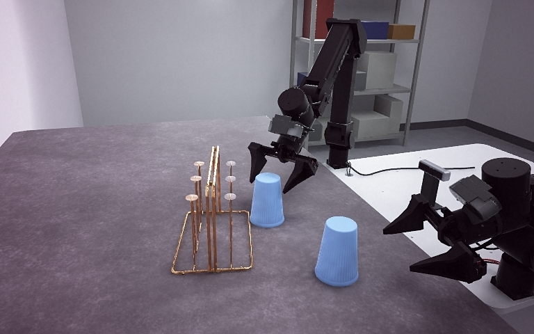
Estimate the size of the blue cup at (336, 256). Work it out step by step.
Actual span ≈ 12.2 cm
Edge pixels: (336, 216), (336, 286)
Span in pixels = 286 − 216 = 70 px
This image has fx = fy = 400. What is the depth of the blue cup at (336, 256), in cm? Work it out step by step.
Distance from the camera = focal length × actual span ÷ span in pixels = 400 × 12.2 ÷ 70 = 69.7 cm
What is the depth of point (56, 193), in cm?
102.0
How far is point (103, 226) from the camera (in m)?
0.874
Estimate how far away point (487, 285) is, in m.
0.727
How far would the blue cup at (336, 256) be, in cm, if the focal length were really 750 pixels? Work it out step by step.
Distance from the camera = focal length × actual span ÷ span in pixels = 750 × 12.2 ÷ 70 = 130.7 cm
